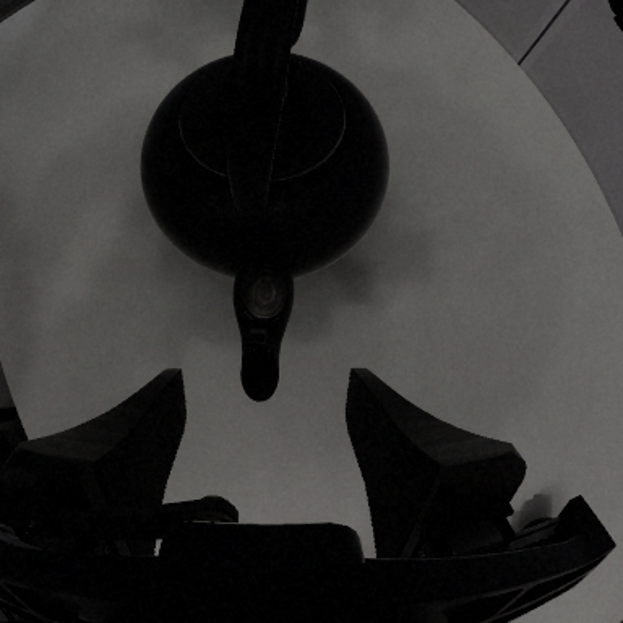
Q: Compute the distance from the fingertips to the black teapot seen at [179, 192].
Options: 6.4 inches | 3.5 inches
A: 3.5 inches
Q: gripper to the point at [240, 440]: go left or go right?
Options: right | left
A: left
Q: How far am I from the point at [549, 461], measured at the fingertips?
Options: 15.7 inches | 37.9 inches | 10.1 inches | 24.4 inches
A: 10.1 inches
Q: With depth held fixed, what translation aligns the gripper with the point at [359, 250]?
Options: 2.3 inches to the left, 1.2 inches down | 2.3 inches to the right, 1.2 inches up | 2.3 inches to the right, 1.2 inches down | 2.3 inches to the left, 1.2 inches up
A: 2.3 inches to the right, 1.2 inches up
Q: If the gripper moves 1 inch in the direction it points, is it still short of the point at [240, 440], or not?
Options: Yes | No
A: Yes
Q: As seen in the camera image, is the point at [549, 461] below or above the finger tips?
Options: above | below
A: below
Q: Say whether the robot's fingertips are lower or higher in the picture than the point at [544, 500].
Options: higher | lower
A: higher
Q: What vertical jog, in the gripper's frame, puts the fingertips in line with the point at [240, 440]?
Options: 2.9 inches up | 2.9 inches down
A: 2.9 inches down
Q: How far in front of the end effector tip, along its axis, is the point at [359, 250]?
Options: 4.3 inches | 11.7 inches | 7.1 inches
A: 4.3 inches
